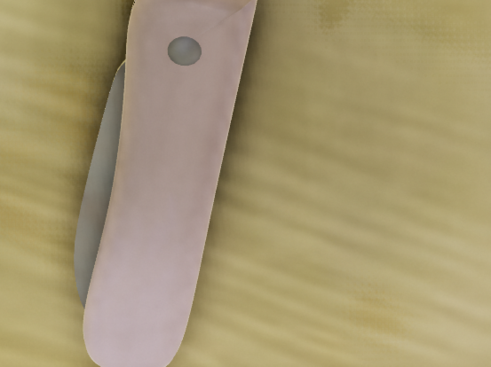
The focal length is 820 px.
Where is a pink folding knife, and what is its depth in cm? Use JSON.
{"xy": [116, 279], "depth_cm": 16.0}
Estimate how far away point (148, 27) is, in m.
0.130
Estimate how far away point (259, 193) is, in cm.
15.9
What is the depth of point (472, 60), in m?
0.141
